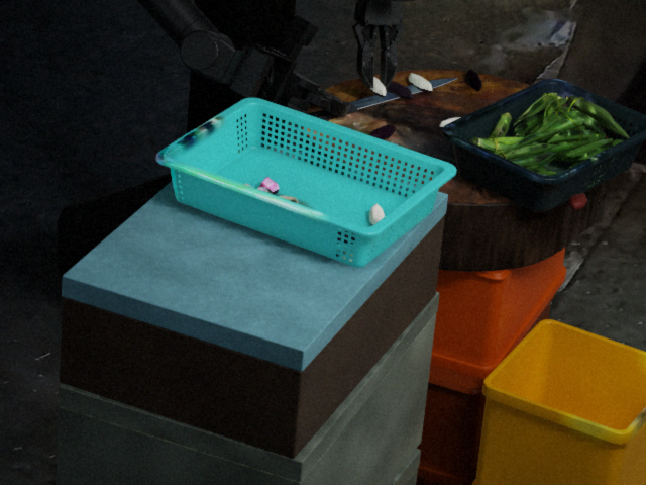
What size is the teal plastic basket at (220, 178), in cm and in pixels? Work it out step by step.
True size ≈ 43.5 cm
Edge pixels: (178, 138), (420, 221)
Size in pixels = √((420 − 178)² + (221 − 138)²) = 256 px
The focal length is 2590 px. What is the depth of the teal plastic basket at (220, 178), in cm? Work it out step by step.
Depth = focal length × true size ÷ size in pixels = 2590 × 43.5 ÷ 256 = 440.1 cm
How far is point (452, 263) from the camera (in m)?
4.662
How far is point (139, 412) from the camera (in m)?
4.196
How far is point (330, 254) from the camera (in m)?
4.255
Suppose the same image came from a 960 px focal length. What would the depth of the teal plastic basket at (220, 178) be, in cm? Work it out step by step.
Depth = focal length × true size ÷ size in pixels = 960 × 43.5 ÷ 256 = 163.1 cm
